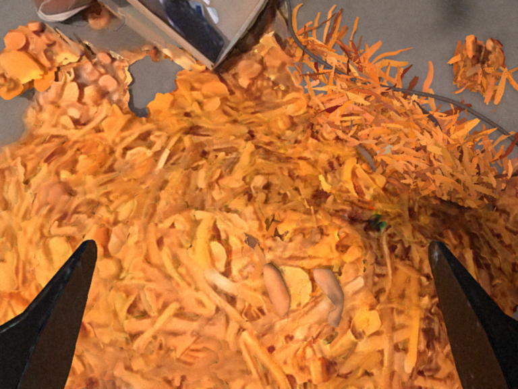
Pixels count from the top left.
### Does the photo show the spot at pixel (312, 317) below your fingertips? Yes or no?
Yes.

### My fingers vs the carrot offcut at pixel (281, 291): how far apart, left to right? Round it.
2 centimetres to the right.

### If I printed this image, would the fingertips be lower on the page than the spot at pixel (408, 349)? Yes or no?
No.

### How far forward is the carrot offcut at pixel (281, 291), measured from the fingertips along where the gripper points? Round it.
~15 centimetres.

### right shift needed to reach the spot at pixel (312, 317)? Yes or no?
Yes.

